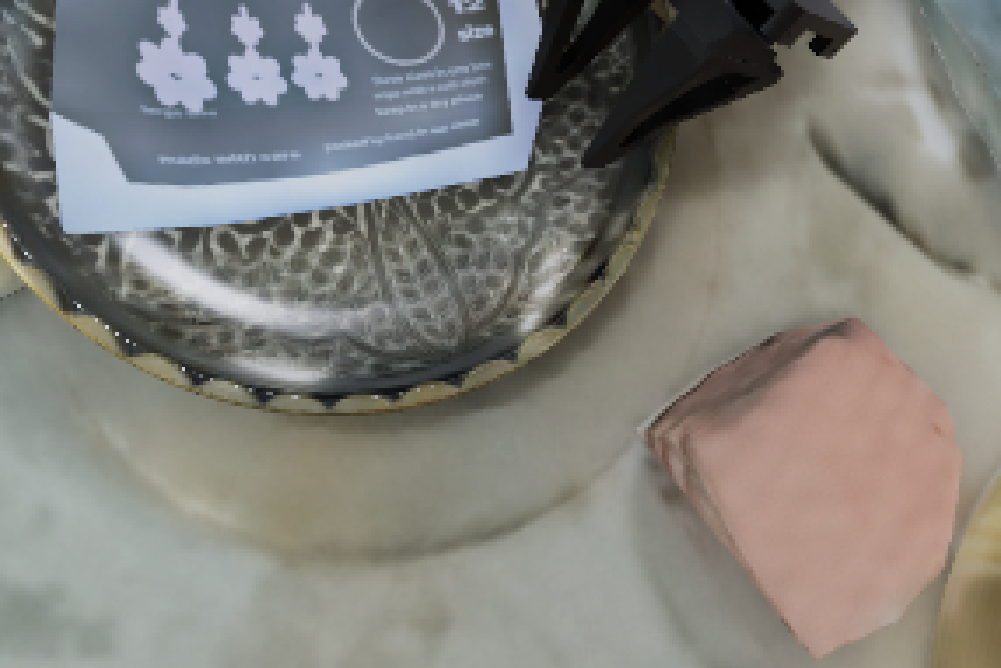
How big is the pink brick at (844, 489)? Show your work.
Physical size: about 12.5 cm
Endpoints: (738, 353), (923, 589)
Apparent size = sqrt((923 - 738)^2 + (589 - 353)^2) = 300 px
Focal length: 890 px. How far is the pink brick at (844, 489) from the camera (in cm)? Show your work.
Distance = focal length * physical size / apparent size = 890 * 12.5 / 300 = 37.1 cm
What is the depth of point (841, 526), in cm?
36.8
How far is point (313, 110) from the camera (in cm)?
36.8
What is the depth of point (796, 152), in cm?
44.3
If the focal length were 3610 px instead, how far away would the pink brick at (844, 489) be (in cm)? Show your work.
Distance = focal length * physical size / apparent size = 3610 * 12.5 / 300 = 150.4 cm
